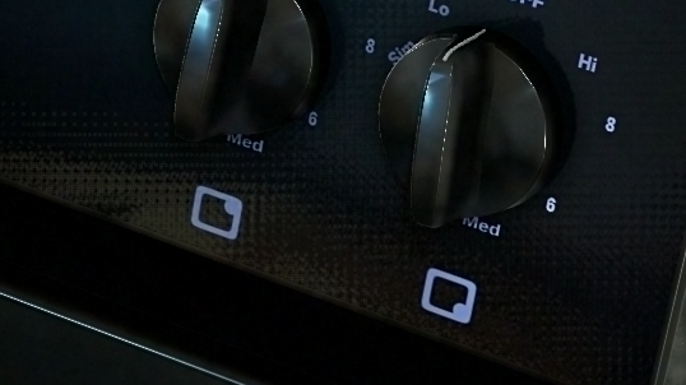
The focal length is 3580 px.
Prompt: need distance point (422, 255) to point (369, 247)
(Unit: centimetres)
Response: 1.6 cm

Prompt: Compute the depth of point (422, 255) in camera coordinates. (Unit: centimetres)
Response: 98.1 cm

Prompt: What's the z-distance of the stove knob at (268, 50) from the camera in centimetres?
Response: 97.1 cm

Prompt: How far off is point (513, 264) from whoever took this picture in centimetres?
Response: 97.0 cm

Prompt: Could you estimate how far point (369, 247) is from the camera in centimetres?
Response: 98.8 cm

Prompt: How far is point (137, 167) from where the picture was taken in centimetres?
Response: 101.5 cm

